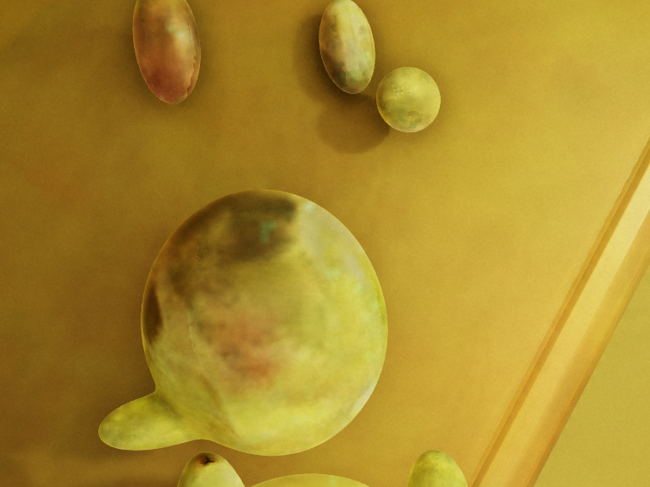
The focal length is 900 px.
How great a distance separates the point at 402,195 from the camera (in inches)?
8.30

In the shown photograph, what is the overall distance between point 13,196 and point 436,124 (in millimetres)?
99

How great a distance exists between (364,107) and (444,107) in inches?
0.74

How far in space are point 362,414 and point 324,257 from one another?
0.240 ft

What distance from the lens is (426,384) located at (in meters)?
0.207

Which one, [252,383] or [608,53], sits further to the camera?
[608,53]

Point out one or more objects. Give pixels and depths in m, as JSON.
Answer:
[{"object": "rounded toy", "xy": [240, 274], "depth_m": 0.140}]

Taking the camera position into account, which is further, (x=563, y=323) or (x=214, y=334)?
(x=563, y=323)

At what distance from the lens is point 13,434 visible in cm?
20.3

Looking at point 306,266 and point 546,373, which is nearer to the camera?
point 306,266

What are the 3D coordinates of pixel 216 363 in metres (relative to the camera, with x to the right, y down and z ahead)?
(-0.017, 0.018, 0.138)

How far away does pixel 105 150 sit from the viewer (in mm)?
210

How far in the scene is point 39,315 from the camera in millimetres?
206

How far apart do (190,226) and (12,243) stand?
0.076 m

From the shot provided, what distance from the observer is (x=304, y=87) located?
0.213 m

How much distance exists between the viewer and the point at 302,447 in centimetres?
14.8

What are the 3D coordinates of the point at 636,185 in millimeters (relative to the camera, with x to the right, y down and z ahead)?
(73, -14, 213)

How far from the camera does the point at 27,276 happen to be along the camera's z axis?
207mm
